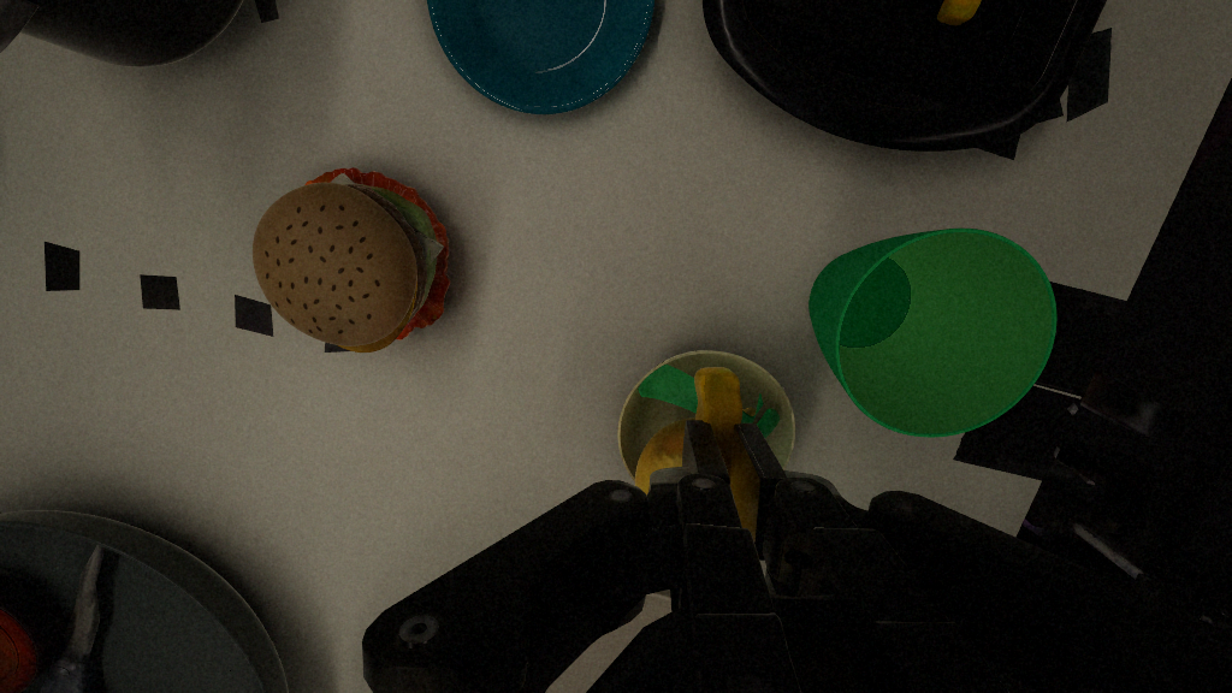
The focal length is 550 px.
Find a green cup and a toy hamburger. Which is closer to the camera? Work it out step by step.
Green cup: at (918, 373), depth ≈ 24.7 cm
Toy hamburger: at (359, 268), depth ≈ 21.7 cm
Comparison: 21.7 < 24.7
Closer to the camera: toy hamburger
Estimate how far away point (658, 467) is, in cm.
24.2
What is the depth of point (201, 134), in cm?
26.6
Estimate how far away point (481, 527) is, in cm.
31.5
